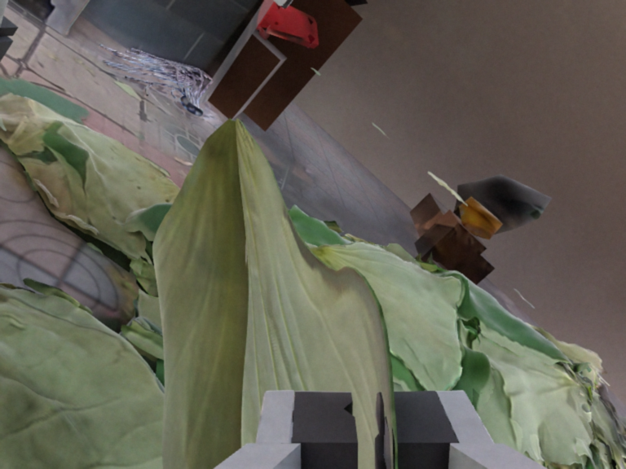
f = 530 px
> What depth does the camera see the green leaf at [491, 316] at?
1.050 m
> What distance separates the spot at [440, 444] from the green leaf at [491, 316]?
1.042 m
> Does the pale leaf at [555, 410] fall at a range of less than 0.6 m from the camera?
no
